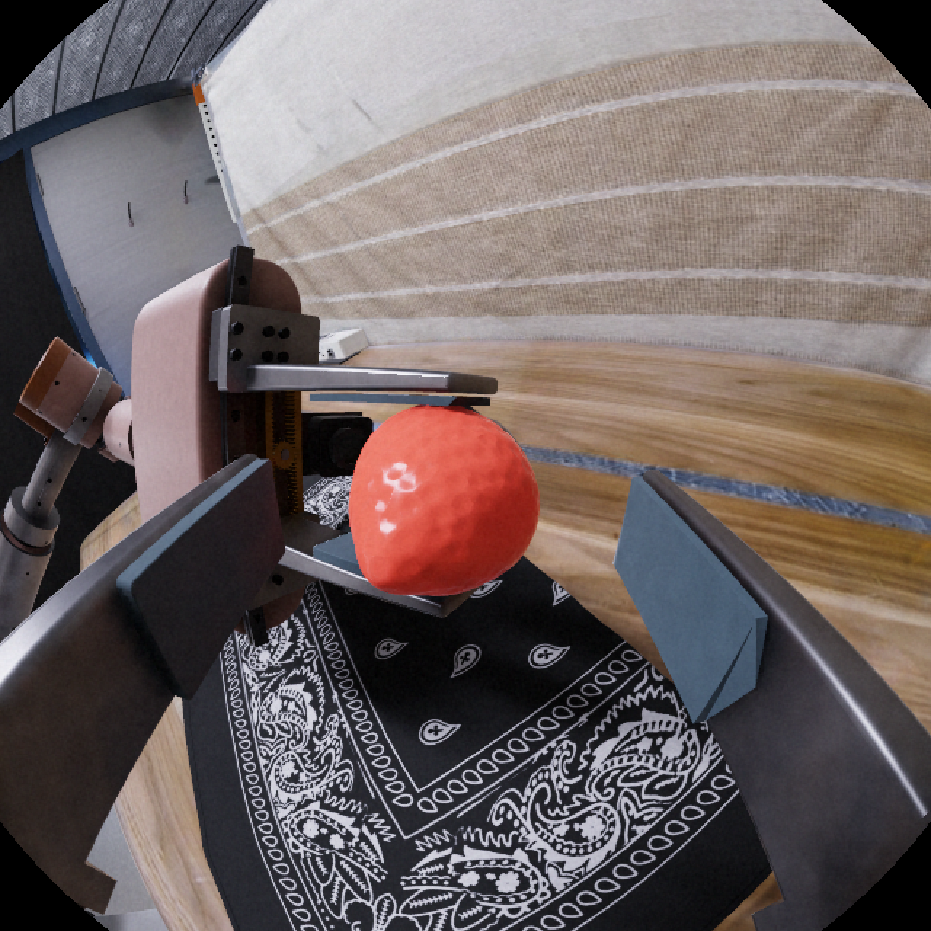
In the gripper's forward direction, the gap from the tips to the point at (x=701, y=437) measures 228 mm.
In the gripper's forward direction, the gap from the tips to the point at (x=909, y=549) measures 50 mm.
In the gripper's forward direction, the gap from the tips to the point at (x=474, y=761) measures 31 mm.
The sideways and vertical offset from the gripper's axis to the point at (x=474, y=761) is 8 mm right and 157 mm down.
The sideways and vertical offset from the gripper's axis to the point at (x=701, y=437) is 208 mm right and 49 mm down.
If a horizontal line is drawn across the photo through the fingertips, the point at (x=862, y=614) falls below it.
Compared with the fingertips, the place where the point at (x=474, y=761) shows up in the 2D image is lower.
